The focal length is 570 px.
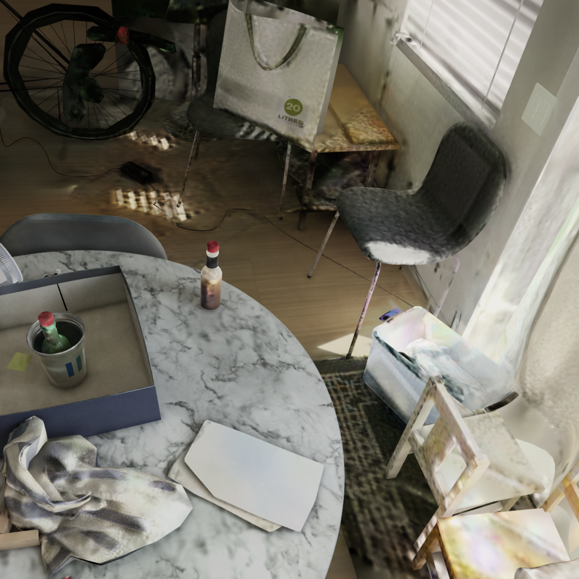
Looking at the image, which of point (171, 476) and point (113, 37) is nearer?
point (171, 476)

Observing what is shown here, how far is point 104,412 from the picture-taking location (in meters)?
0.984

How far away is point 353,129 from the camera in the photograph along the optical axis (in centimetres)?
255.7

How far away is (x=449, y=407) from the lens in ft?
4.753

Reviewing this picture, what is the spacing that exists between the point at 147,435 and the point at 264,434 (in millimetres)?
215

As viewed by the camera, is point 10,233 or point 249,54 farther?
point 249,54

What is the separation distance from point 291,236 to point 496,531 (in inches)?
63.99

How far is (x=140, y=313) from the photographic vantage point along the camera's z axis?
1255mm

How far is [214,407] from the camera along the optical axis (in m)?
1.103

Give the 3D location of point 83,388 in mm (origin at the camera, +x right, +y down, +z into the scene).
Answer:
(-393, 189, 1093)

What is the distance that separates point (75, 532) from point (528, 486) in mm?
1233

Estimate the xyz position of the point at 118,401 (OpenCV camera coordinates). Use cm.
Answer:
(-29.0, 18.9, 97.1)

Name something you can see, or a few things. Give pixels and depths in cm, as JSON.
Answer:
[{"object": "striped dish cloth", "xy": [89, 506], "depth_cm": 88.5}, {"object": "tote bag", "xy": [285, 98], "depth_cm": 235.7}, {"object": "white papers", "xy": [236, 463], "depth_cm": 100.9}, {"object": "bicycle", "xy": [81, 54], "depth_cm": 275.0}, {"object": "chair", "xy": [381, 230], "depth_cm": 207.3}]

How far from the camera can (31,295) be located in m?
1.140

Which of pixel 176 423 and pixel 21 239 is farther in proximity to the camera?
pixel 21 239

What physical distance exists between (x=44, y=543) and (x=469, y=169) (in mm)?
1723

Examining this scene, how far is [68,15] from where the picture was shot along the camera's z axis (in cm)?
265.7

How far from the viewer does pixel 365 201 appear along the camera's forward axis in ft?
7.196
